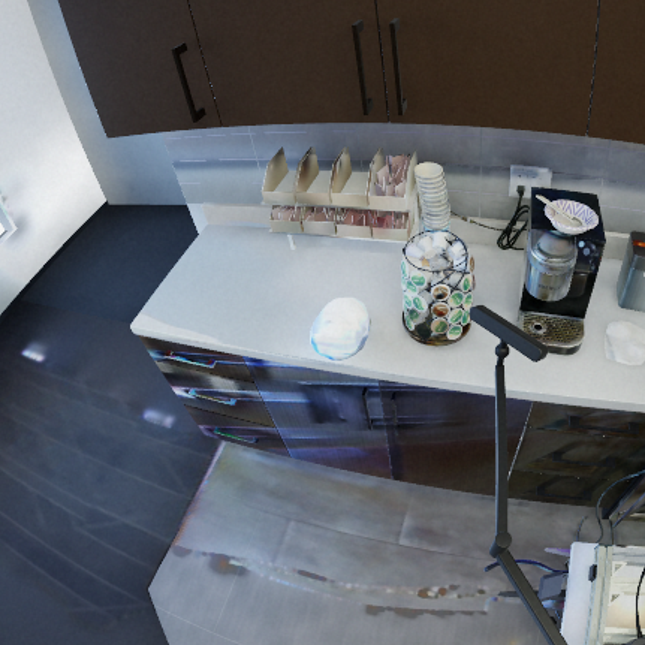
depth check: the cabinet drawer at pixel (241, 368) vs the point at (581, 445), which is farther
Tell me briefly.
The cabinet drawer at pixel (241, 368) is deeper.
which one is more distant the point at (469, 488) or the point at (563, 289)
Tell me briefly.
That's the point at (469, 488).
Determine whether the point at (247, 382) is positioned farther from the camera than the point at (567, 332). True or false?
true
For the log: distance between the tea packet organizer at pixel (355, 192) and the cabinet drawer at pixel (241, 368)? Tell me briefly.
Straight line: 2.3ft.
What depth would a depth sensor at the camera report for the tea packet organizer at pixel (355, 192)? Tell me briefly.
Its depth is about 4.7ft.
